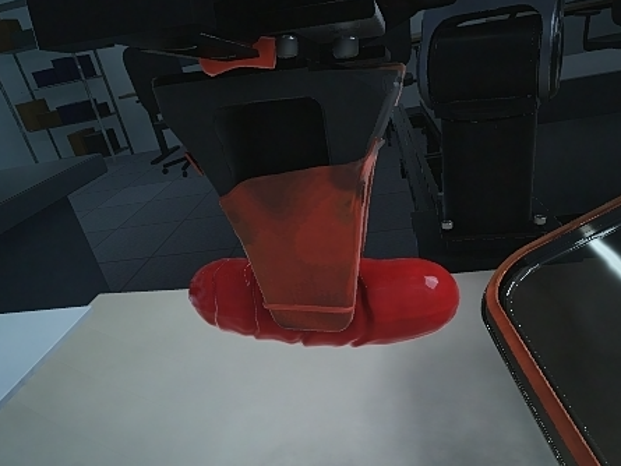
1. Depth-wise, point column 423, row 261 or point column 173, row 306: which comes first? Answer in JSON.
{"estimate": "point column 423, row 261"}
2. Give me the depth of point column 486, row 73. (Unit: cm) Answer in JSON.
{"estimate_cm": 31.4}
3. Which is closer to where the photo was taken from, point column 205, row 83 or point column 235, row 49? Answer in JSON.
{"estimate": "point column 235, row 49"}
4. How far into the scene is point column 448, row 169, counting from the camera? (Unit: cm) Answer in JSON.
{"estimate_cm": 36.1}
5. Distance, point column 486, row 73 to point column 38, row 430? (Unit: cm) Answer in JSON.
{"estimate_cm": 39.8}
